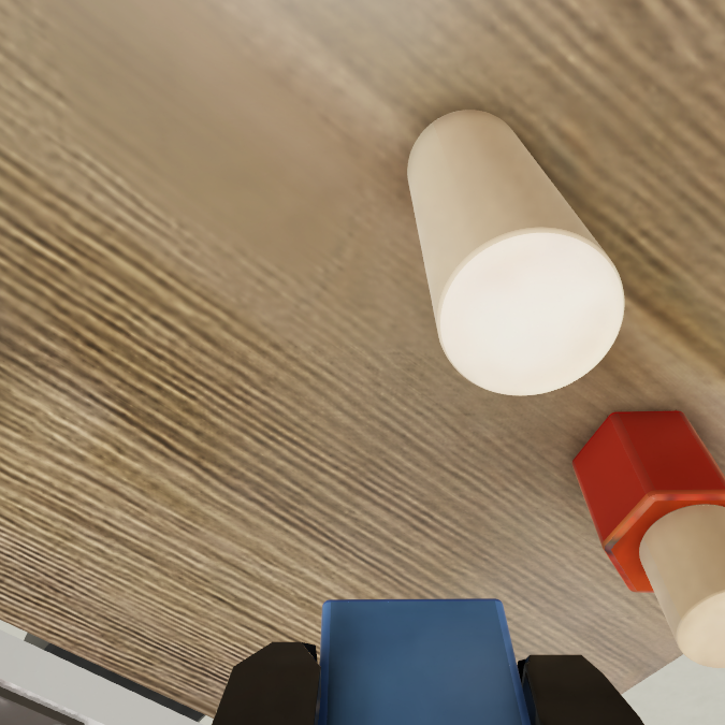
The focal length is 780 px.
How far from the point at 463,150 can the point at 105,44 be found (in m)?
0.09

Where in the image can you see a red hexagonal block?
(673, 458)

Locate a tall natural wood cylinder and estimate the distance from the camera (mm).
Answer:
(534, 328), 123 mm

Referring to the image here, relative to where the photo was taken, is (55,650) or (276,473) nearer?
(276,473)

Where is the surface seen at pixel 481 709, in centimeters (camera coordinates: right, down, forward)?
(1.7, 4.8, 10.6)

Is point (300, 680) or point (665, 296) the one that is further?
point (665, 296)

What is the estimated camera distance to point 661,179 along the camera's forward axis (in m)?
0.20

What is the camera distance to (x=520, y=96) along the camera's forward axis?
193 millimetres

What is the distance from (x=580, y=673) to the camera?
0.11 m

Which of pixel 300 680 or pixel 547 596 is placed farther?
pixel 547 596

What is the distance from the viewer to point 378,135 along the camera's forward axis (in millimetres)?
197

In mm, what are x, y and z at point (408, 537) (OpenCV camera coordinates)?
(16, 60, 264)

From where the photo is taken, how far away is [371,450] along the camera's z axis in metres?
0.25

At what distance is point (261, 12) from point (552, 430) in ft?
0.47

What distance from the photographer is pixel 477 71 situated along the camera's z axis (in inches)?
7.47

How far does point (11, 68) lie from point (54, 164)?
24 mm

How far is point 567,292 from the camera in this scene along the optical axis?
0.395 ft

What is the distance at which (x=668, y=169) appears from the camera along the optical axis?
201 millimetres

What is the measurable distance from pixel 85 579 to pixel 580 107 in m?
0.22
